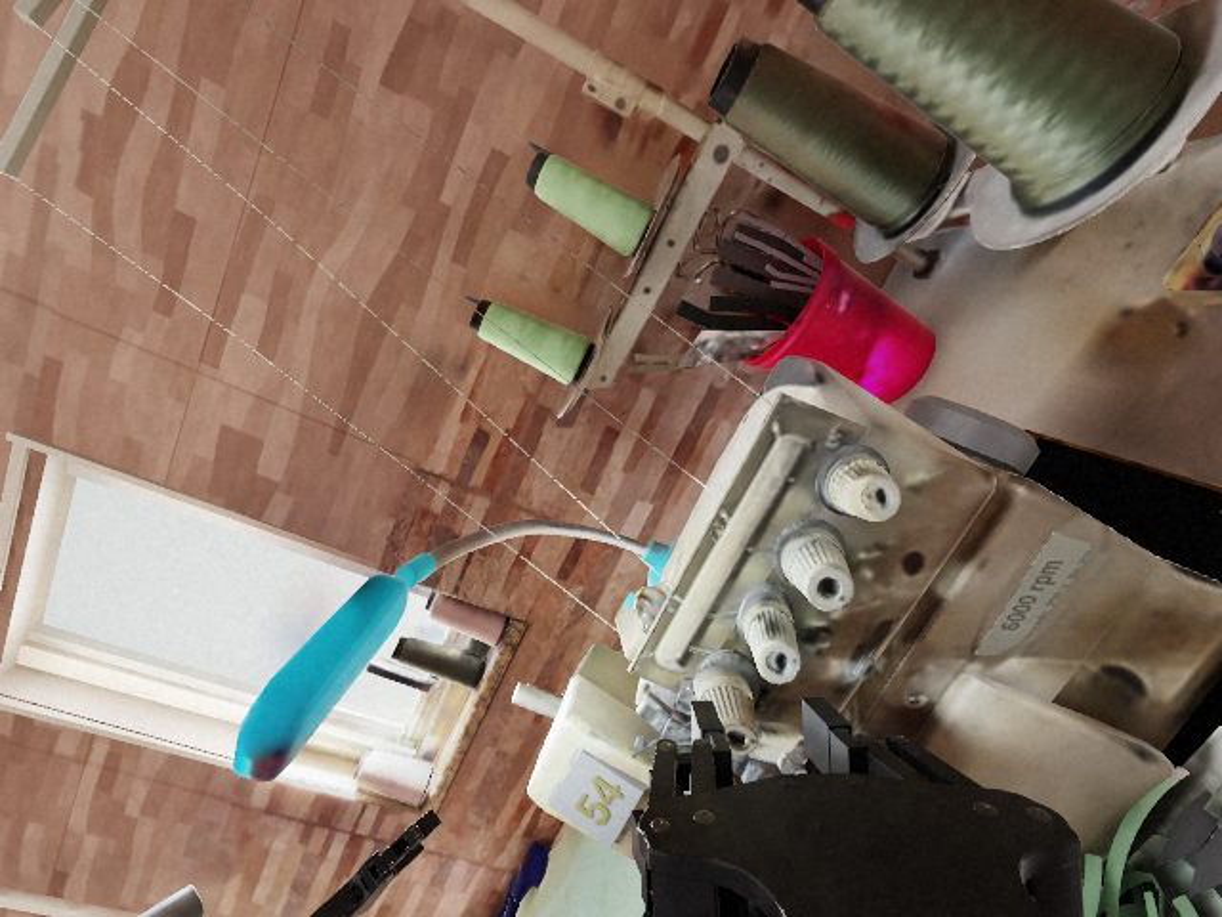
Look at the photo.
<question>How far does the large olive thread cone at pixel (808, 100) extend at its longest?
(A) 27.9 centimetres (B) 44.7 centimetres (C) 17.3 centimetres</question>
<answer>C</answer>
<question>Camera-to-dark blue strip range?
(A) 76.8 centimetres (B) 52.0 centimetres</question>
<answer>A</answer>
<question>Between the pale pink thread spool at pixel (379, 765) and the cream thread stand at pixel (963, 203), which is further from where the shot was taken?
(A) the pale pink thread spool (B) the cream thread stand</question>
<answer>A</answer>
